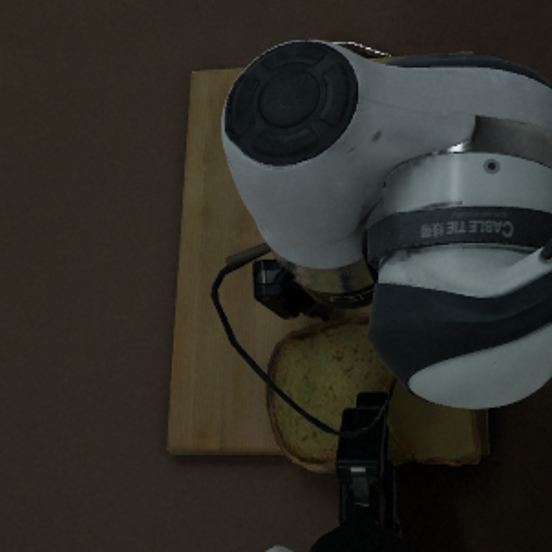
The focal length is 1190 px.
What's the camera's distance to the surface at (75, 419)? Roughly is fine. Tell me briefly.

I'd estimate 37 inches.

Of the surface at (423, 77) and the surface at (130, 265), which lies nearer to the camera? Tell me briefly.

Should be the surface at (423, 77).

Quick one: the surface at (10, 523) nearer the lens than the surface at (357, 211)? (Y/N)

N

